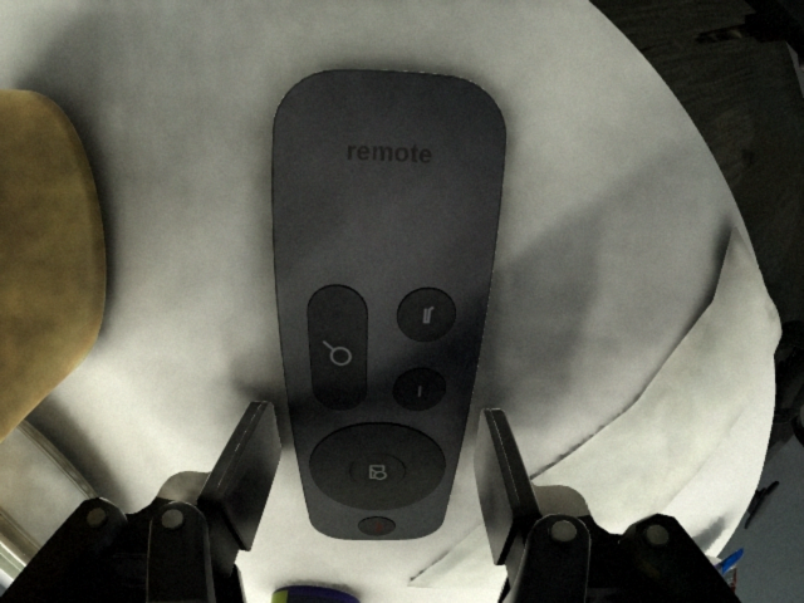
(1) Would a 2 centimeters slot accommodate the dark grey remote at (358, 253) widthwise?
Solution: no
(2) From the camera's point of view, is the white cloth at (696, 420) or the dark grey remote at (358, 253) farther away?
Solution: white cloth
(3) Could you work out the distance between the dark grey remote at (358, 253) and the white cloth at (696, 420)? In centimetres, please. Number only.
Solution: 15.8
